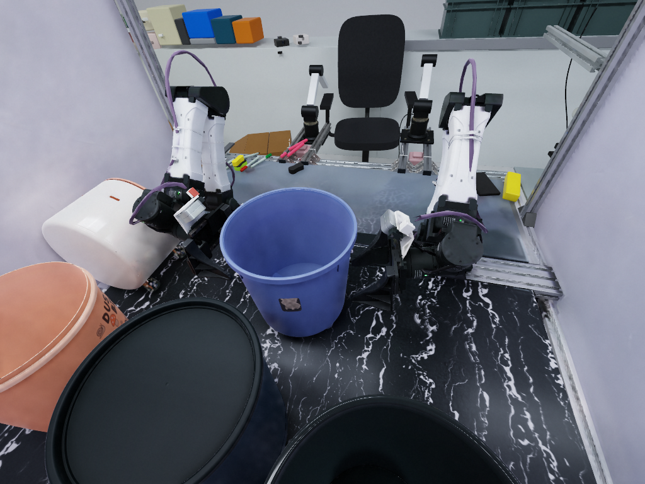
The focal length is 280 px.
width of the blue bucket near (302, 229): 23 cm
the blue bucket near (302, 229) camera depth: 66 cm
